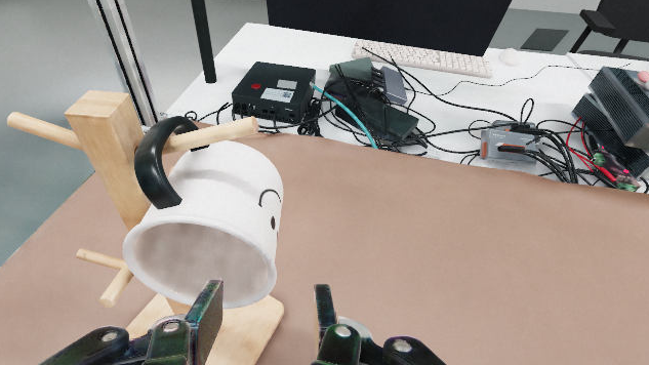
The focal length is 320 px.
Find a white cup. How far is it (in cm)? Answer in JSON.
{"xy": [193, 235], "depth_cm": 25.9}
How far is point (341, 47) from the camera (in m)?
1.119
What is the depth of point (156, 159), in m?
0.173
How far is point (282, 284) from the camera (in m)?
0.456
